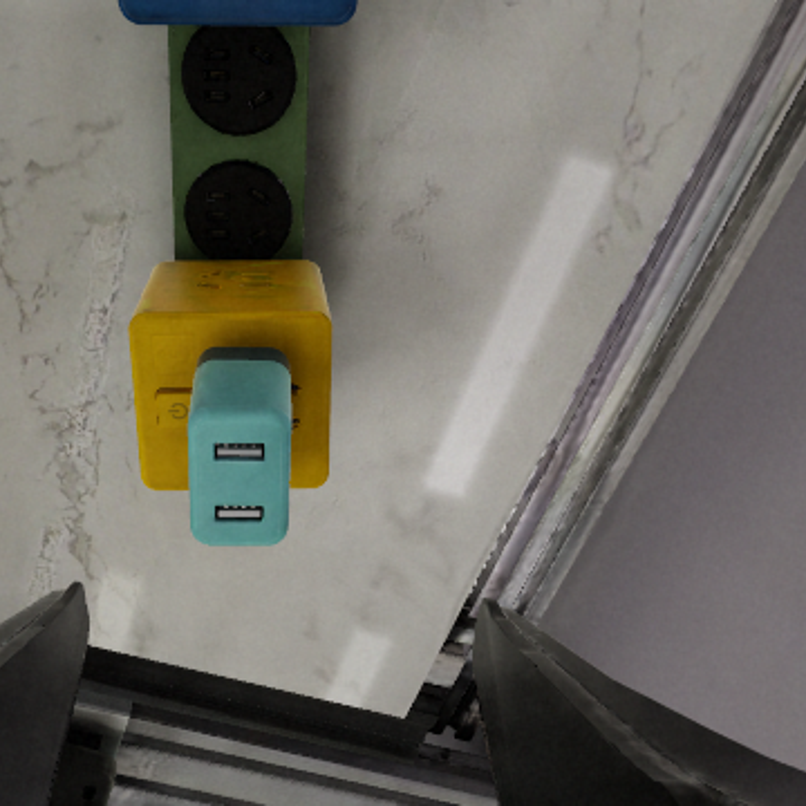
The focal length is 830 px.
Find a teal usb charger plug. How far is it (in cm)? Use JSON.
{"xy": [225, 424], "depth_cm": 20.4}
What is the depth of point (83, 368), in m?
0.34
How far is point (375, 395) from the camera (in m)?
0.35
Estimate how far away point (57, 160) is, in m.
0.31
